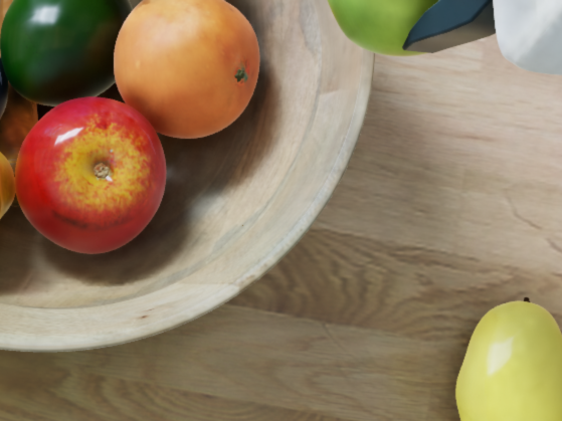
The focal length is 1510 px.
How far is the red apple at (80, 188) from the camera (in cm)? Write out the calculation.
True span ≈ 7.8 cm
Endpoints: (45, 236), (138, 111)
Apparent span = √((138 − 45)² + (236 − 111)²) = 156 px
Distance = focal length × true span / apparent span = 1510 × 7.8 / 156 = 75.5 cm
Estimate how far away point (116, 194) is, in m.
0.742
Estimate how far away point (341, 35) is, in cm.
77.0
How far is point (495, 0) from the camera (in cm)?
57.0
